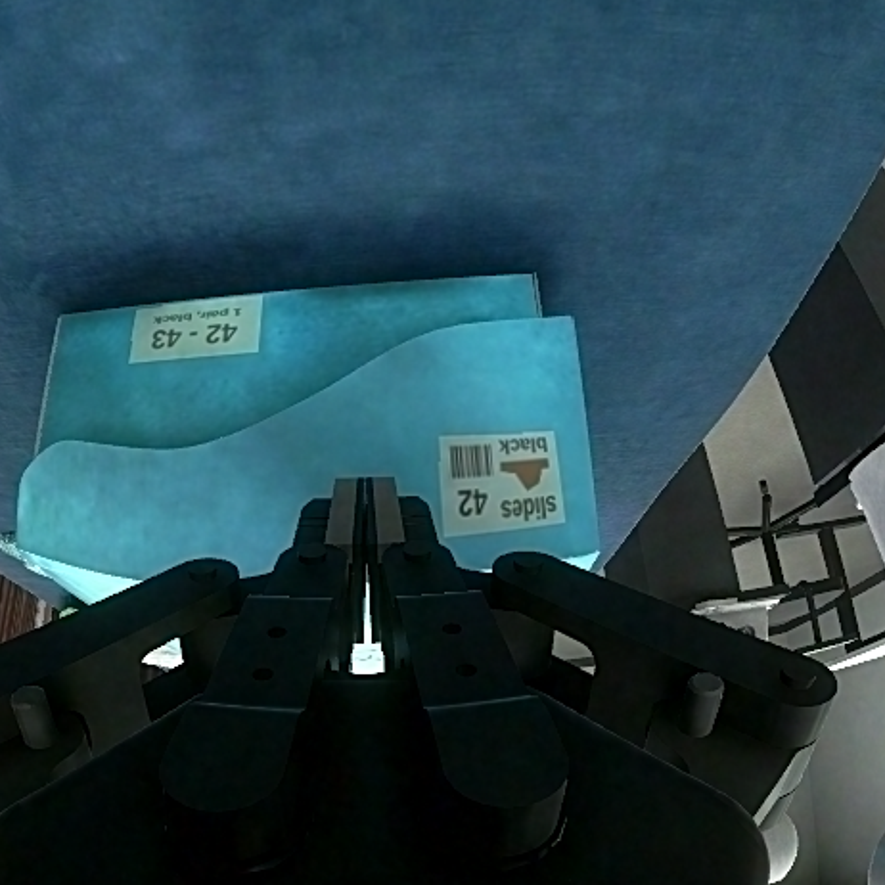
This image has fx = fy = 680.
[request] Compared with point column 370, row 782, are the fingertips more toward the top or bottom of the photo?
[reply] Top.
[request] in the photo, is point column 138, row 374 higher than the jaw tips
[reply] Yes.
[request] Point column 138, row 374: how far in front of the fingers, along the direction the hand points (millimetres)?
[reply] 103 millimetres.
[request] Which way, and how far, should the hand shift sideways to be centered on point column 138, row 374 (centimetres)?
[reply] 8.6 centimetres left.
